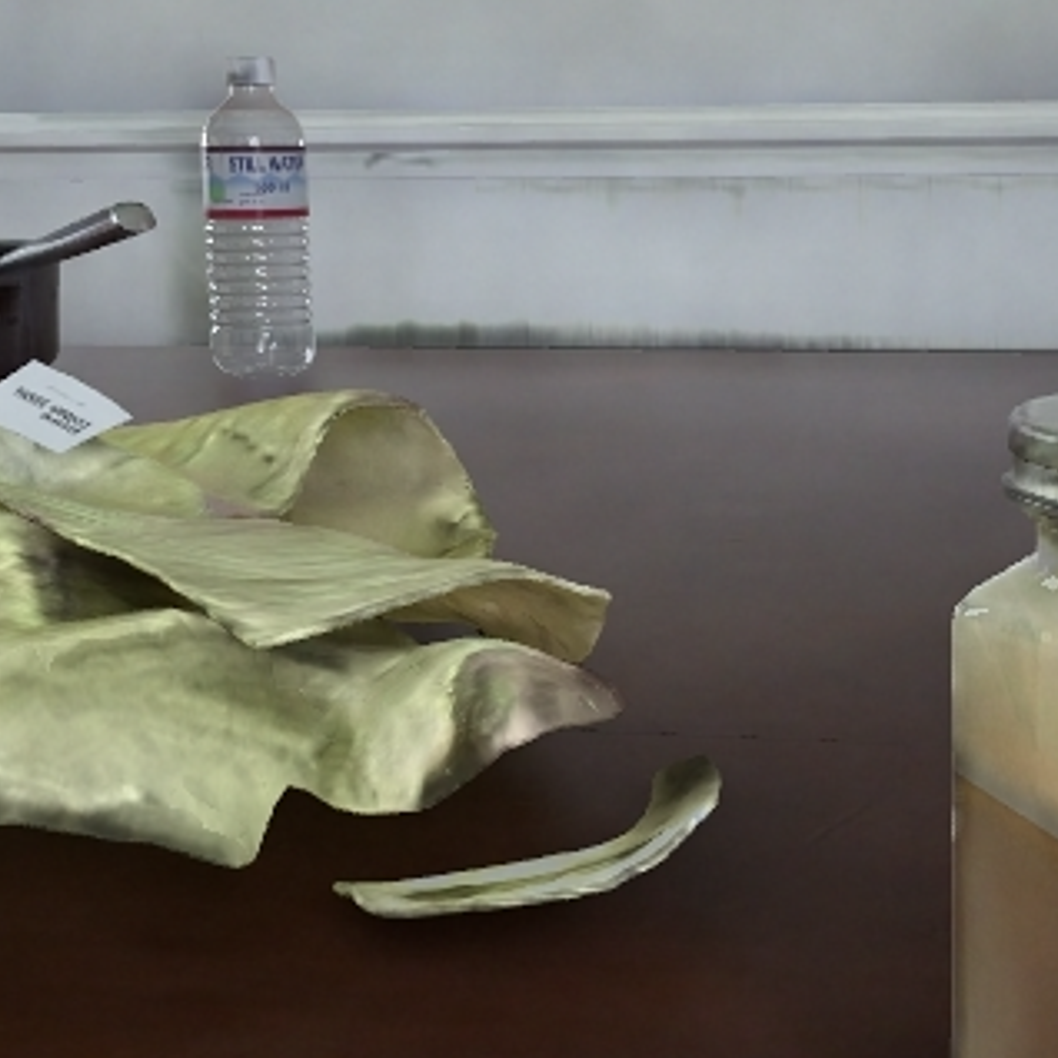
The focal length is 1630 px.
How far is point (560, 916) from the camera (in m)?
0.296
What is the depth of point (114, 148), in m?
1.179
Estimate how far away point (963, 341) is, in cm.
112.6
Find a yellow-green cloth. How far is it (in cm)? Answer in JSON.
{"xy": [211, 657], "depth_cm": 29.3}
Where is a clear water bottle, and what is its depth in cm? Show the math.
Location: (251, 344)
Edge pixels: (251, 83), (263, 375)
Size in the image = √((263 − 251)² + (375 − 83)²) = 292 px
Physical size ≈ 17.9 cm
Depth = focal length × physical size ÷ size in the image = 1630 × 17.9 ÷ 292 = 99.9 cm
